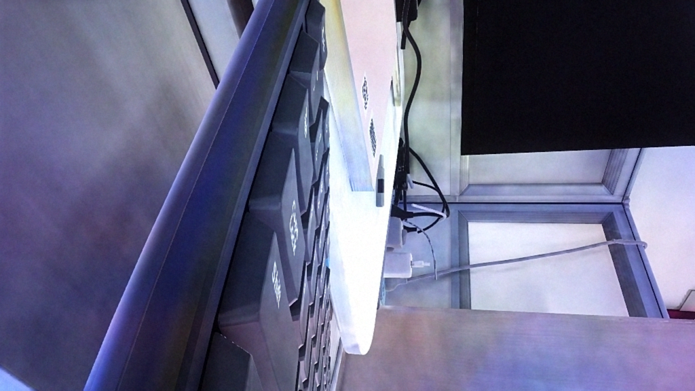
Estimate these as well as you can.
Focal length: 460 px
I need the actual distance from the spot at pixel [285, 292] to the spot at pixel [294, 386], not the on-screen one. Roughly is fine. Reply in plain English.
I get 2 cm.
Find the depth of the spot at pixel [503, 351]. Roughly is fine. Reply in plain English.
I'd say 55 cm.
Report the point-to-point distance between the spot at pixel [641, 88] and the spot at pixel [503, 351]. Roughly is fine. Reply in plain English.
Approximately 37 cm.
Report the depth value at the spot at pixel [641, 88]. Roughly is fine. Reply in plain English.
Roughly 58 cm from the viewpoint.
